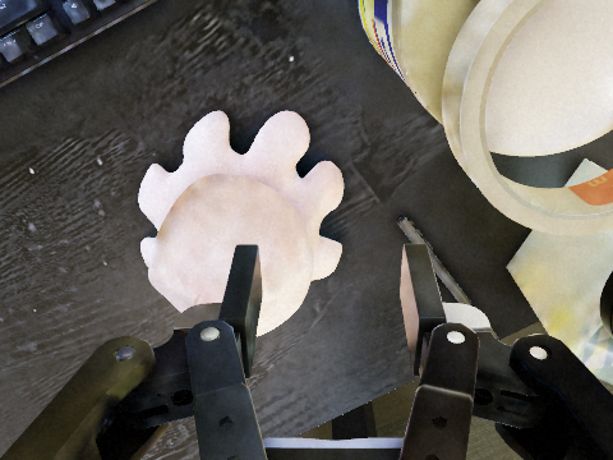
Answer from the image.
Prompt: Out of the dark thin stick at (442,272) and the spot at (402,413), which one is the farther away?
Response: spot at (402,413)

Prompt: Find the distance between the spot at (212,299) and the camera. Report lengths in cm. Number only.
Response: 36.0

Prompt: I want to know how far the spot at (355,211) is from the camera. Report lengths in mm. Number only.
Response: 454

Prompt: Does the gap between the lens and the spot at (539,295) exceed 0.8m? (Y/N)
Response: N

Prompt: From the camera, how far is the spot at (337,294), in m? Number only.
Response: 0.487

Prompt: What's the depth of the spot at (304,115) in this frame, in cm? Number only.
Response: 42.2

